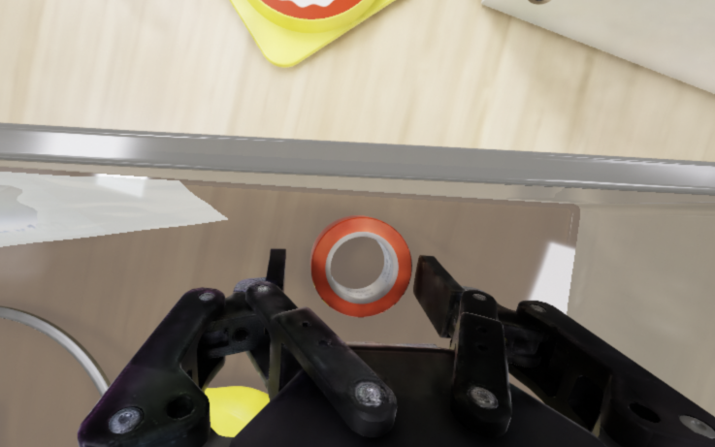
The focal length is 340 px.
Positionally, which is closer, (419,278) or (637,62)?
(419,278)

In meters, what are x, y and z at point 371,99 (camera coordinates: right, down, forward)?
(0.005, -0.069, 0.189)

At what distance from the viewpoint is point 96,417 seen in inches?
2.35

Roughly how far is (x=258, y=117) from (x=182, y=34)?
0.193 ft

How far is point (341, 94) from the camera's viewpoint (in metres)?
0.186

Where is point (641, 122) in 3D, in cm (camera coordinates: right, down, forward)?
(15.8, -5.8, 21.7)

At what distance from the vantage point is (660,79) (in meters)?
0.217

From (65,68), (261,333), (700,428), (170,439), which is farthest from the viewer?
(65,68)

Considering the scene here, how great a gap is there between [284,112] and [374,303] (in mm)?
112

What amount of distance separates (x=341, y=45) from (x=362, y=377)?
0.560ft

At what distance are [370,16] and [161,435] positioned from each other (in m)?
0.203

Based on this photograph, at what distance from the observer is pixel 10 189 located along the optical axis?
0.119 meters

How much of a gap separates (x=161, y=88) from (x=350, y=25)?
0.107 meters

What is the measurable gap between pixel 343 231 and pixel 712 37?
191mm

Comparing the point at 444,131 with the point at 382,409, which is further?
the point at 444,131

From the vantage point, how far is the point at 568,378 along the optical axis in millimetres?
114

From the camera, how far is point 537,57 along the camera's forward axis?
204mm

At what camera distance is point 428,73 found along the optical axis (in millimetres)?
194

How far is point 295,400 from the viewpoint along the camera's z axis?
7.5cm

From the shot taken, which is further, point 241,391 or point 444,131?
point 444,131

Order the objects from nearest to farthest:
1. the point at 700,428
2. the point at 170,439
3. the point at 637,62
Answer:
the point at 170,439 < the point at 700,428 < the point at 637,62

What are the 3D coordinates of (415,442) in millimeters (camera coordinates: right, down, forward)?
(11, 45, 71)

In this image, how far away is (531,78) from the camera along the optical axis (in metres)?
0.204
